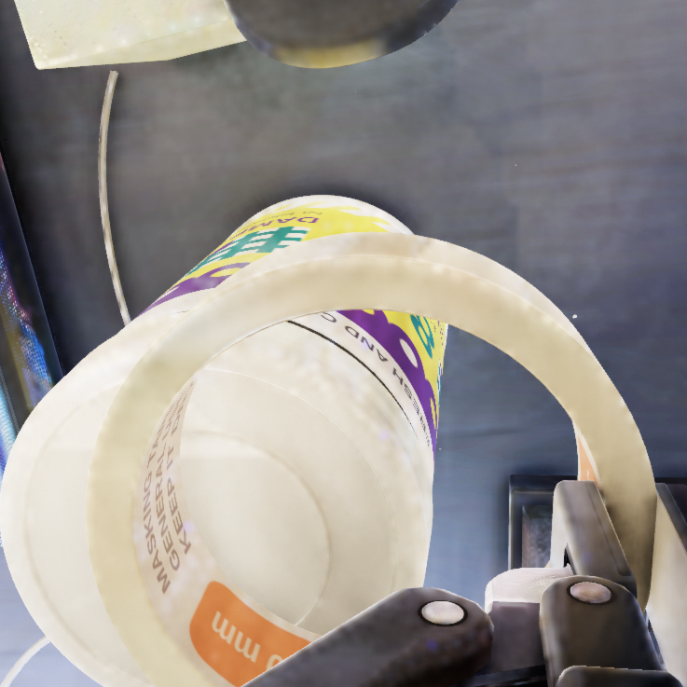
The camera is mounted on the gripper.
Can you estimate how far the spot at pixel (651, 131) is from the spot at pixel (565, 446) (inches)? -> 5.6 in.
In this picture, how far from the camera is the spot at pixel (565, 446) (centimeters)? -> 44.0 cm.
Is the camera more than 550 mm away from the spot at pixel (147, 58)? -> No.
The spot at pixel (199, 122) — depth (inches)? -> 16.4 in.
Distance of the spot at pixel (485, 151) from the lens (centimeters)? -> 40.5 cm.
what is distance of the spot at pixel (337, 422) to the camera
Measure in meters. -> 0.225 m.
